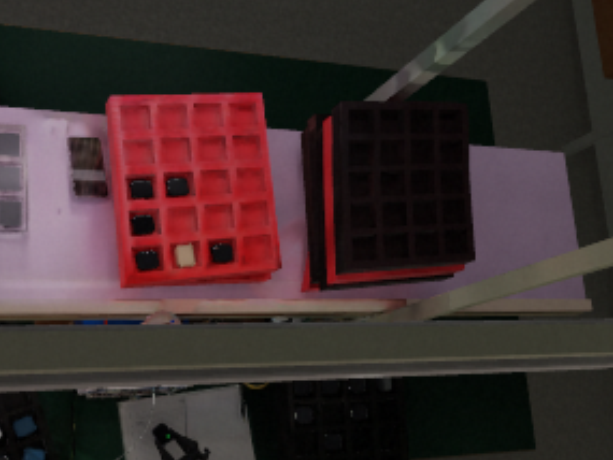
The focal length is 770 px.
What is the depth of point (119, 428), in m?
1.771
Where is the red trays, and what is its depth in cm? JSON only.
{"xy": [211, 125], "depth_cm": 164.2}
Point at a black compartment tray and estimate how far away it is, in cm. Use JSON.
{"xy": [392, 216], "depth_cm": 157.0}
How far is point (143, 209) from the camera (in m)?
1.536
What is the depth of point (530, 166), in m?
1.999
